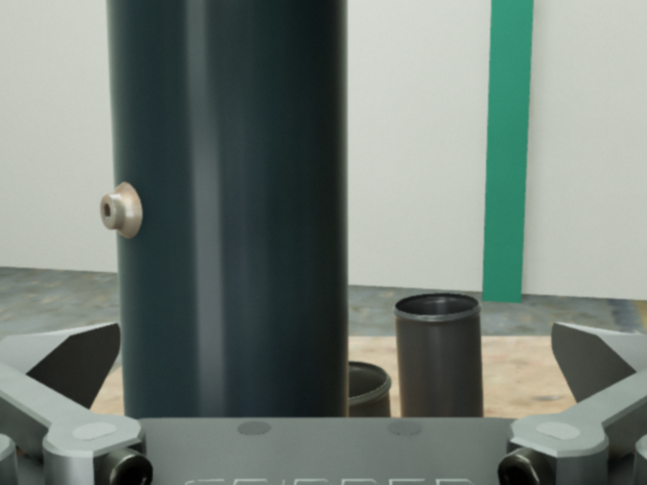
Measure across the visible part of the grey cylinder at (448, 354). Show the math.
True size: about 8.3 cm
Edges: (397, 356), (482, 354)
Size in the image = sqrt((482 - 397)^2 + (356 - 354)^2) = 85 px
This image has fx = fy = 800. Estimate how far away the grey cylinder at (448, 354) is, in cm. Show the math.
Depth = focal length * true size / size in the image = 800 * 8.3 / 85 = 78.1 cm
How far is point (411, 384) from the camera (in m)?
0.777
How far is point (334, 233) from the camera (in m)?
0.276
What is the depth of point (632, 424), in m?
0.097
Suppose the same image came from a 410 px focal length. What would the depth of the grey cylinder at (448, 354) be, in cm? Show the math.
Depth = focal length * true size / size in the image = 410 * 8.3 / 85 = 40.0 cm
